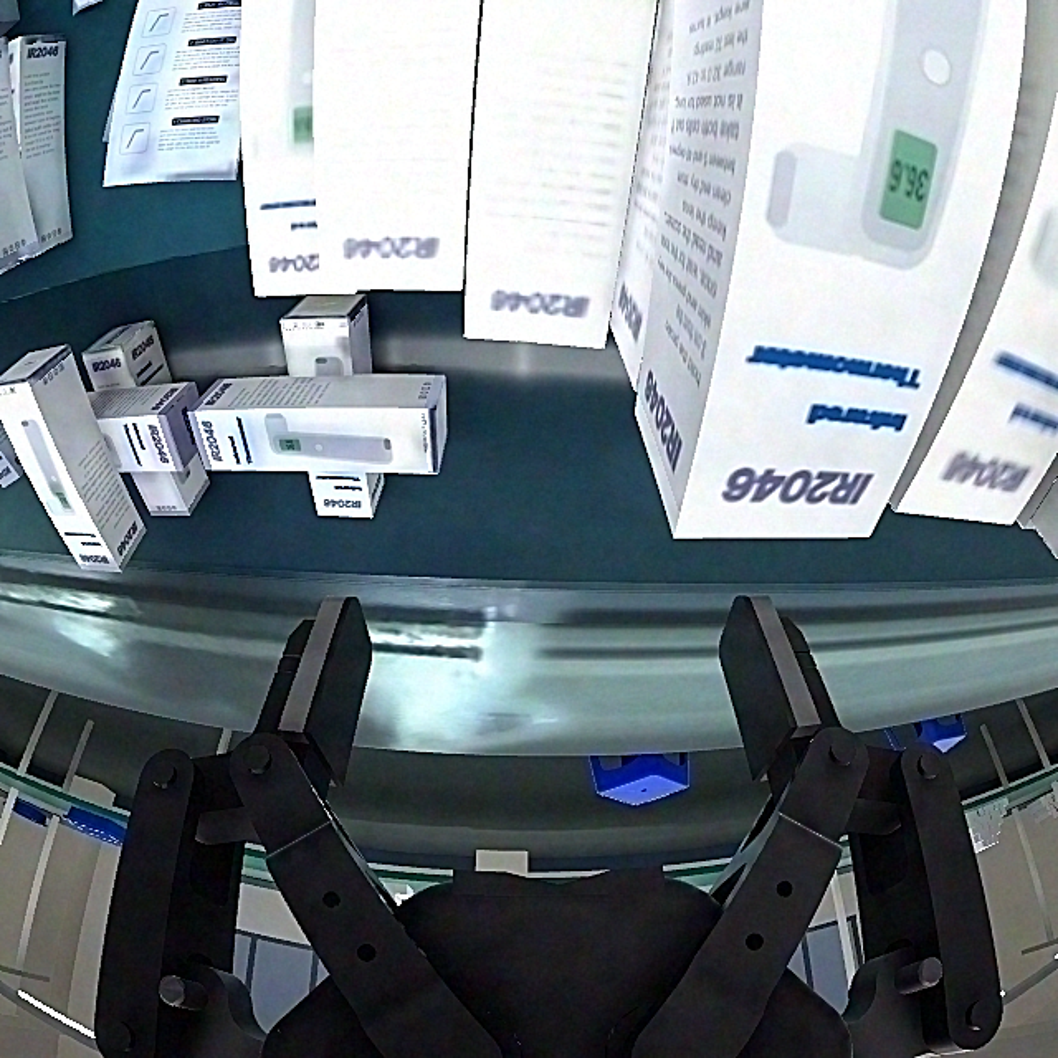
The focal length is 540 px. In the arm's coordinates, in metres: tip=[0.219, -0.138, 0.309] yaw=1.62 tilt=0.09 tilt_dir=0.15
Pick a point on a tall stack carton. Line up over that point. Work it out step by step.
Tall stack carton: at (544, 114)
Going straight down, the gripper lands at: (531, 266)
Error right in the picture ≈ 0.000 m
Error up in the picture ≈ 0.102 m
Picture right, in the arm's axes = (cos(yaw), sin(yaw)) = (cos(1.62), sin(1.62)) = (-0.049, 0.999)
Picture up, in the arm's axes = (-sin(yaw), cos(yaw)) = (-0.999, -0.049)
Move = error right * picture right + error up * picture up = 0.000 * (-0.049, 0.999) + 0.102 * (-0.999, -0.049) = (-0.102, -0.005) m
New position = tip + move = (0.219, -0.138) + (-0.102, -0.005) = (0.117, -0.143) m
Length of the move = sqrt((-0.102)^2 + (-0.005)^2) = 0.102 m
Lined up before the move (within 0.02 m)? 0.102 >= 0.02, so no
